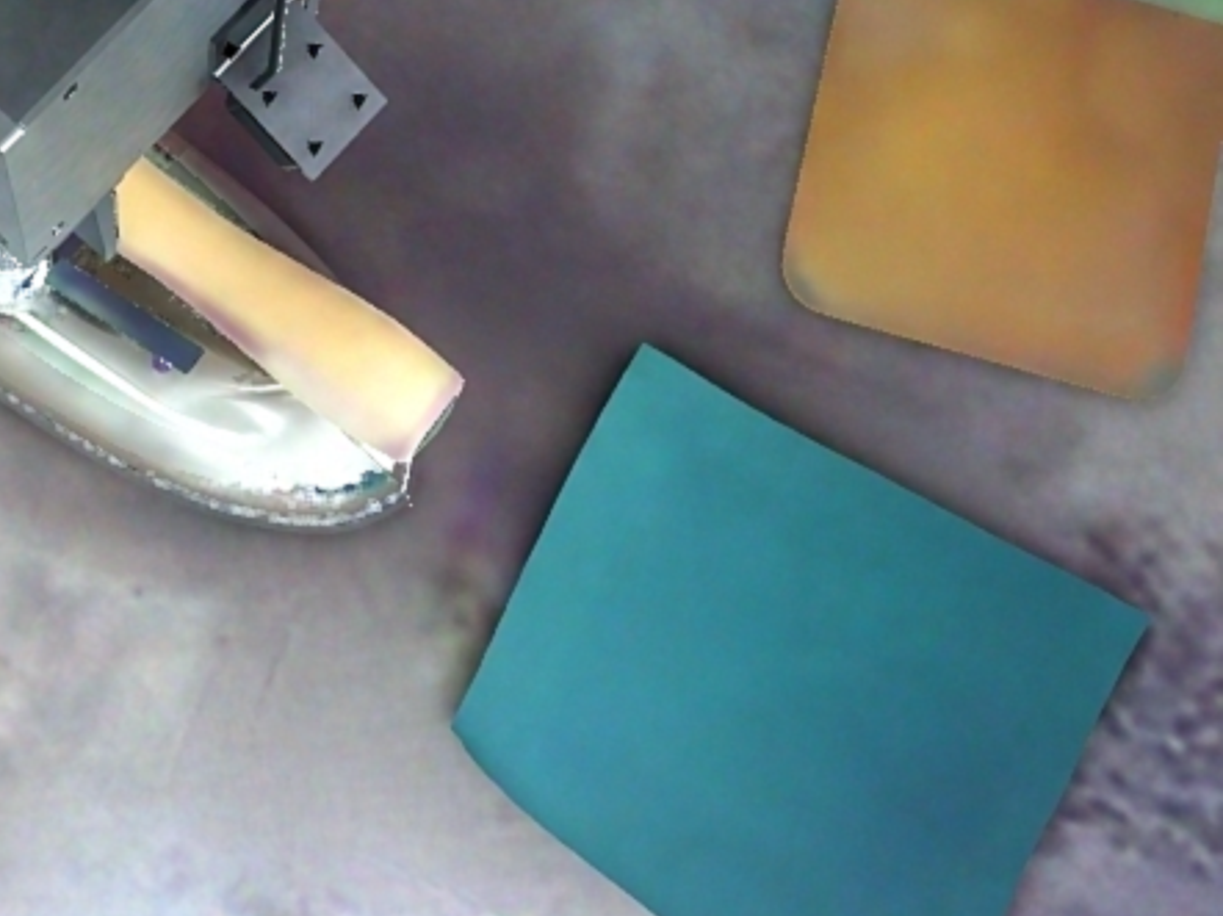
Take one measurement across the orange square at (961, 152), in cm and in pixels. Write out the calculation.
Physical size ≈ 15.4 cm
Edge pixels: (814, 112), (1208, 219)
Size in the image = sqrt((1208 - 814)^2 + (219 - 112)^2) = 408 px
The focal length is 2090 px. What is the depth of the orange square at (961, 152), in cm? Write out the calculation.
Depth = focal length * physical size / size in the image = 2090 * 15.4 / 408 = 78.9 cm
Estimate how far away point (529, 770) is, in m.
0.717
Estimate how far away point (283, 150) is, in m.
0.487
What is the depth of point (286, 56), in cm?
48.5
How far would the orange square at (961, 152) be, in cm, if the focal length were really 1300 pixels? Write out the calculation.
Depth = focal length * physical size / size in the image = 1300 * 15.4 / 408 = 49.1 cm
